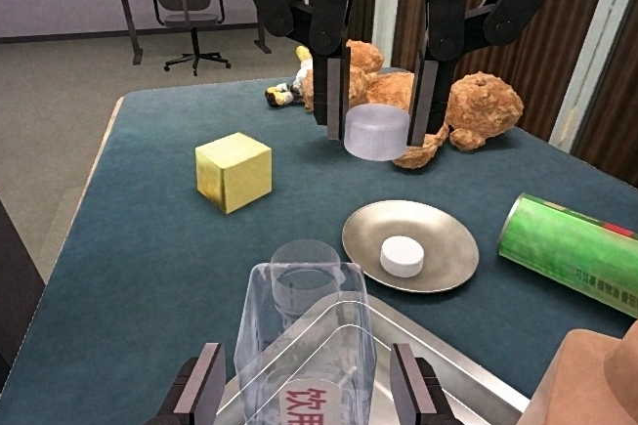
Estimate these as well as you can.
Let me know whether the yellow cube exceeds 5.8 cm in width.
Yes
